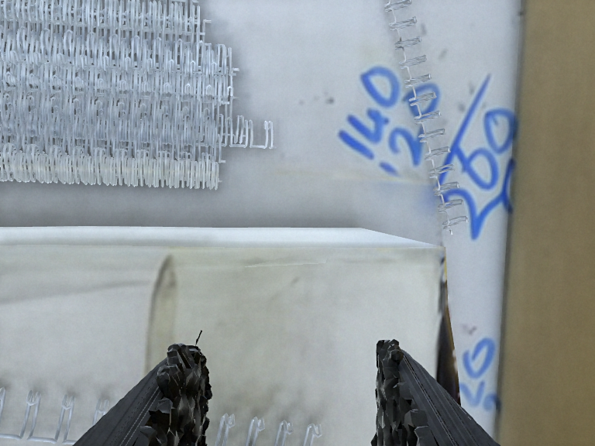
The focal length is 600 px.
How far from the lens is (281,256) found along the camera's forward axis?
6.79 inches

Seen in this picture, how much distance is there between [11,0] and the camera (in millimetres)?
235

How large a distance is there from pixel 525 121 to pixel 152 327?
0.197 m

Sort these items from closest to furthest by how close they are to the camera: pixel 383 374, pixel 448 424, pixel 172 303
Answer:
pixel 448 424, pixel 383 374, pixel 172 303

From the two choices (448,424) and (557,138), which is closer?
(448,424)

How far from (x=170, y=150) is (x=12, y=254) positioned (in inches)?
4.21

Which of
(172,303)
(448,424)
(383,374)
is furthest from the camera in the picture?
(172,303)

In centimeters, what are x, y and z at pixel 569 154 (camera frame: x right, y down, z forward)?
(10.9, -2.7, 23.8)

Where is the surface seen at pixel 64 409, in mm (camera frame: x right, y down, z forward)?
(-62, 50, 158)

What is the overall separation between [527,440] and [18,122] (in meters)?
0.258

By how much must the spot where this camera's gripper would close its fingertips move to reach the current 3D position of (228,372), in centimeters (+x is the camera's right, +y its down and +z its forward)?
(-1.8, 1.7, 6.9)

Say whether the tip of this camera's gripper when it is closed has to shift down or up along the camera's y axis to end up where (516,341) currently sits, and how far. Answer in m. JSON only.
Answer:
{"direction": "down", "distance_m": 0.030}

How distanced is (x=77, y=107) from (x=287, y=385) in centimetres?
14.1

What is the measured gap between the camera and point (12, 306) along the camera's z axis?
0.500ft

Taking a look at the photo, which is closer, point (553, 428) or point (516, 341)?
point (553, 428)

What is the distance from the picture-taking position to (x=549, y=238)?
0.252 m

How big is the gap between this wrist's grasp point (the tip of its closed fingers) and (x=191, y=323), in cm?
7.0

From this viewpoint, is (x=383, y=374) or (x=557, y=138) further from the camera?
(x=557, y=138)

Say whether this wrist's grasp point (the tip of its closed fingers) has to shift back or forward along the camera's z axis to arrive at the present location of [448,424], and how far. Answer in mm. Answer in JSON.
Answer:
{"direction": "back", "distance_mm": 31}

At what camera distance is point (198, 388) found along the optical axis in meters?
0.095

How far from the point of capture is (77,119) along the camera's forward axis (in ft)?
0.781

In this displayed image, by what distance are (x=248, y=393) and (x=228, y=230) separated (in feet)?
0.281

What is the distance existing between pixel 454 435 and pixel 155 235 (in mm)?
151

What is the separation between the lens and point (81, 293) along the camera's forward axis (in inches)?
6.15

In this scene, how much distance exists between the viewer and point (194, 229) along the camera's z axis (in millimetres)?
240

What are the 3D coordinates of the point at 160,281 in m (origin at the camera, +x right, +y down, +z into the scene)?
(-0.037, 0.016, 0.161)

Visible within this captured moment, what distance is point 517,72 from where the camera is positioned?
281 mm
